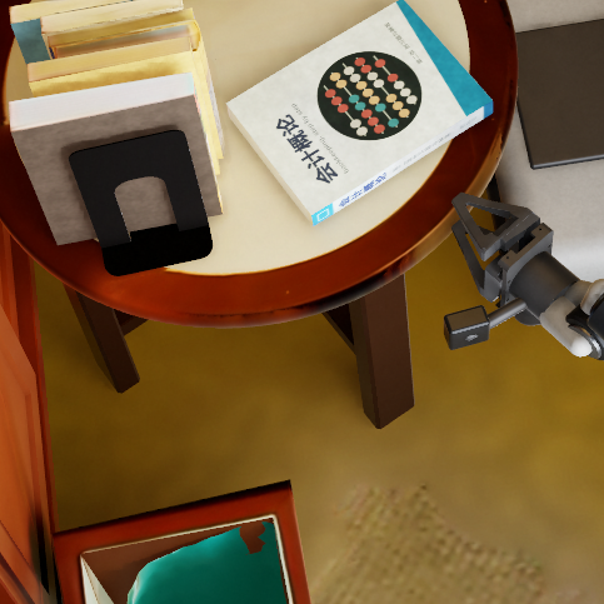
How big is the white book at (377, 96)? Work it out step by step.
Actual size ≈ 23.5 cm
Edges: (267, 166), (449, 51)
Size in pixels = √((449 − 267)² + (166 − 51)²) = 215 px
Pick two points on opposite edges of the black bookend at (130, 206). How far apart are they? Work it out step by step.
Actual size ≈ 11.7 cm
Edges: (90, 217), (200, 189)
Size in pixels = √((200 − 90)² + (217 − 189)²) = 114 px
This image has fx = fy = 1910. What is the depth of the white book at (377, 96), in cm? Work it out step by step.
Depth = focal length × actual size ÷ size in pixels = 1910 × 23.5 ÷ 215 = 208.8 cm
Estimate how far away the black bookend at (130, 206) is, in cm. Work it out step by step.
Depth = focal length × actual size ÷ size in pixels = 1910 × 11.7 ÷ 114 = 196.0 cm
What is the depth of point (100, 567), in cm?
210.2
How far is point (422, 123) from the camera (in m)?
2.009
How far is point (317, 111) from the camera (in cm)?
203.7
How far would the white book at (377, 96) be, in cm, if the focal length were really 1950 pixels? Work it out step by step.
Depth = focal length × actual size ÷ size in pixels = 1950 × 23.5 ÷ 215 = 213.1 cm
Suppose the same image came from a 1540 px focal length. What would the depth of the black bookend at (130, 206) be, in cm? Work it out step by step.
Depth = focal length × actual size ÷ size in pixels = 1540 × 11.7 ÷ 114 = 158.1 cm
